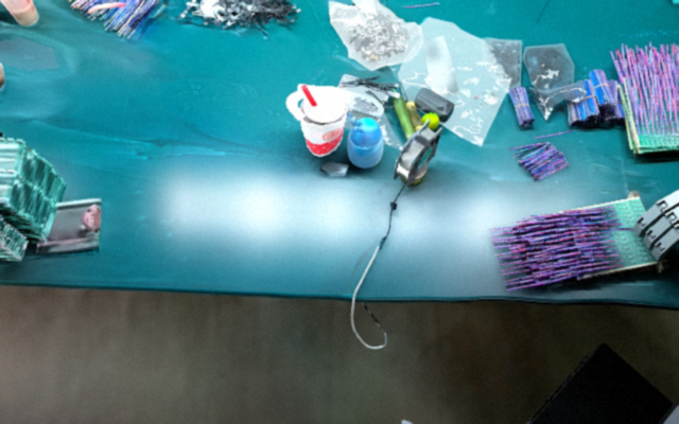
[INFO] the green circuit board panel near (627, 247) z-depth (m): 1.55
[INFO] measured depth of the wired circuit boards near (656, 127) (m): 1.67
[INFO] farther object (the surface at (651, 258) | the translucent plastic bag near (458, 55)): translucent plastic bag near (458, 55)
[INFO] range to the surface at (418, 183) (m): 1.64
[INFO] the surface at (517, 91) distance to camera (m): 1.73
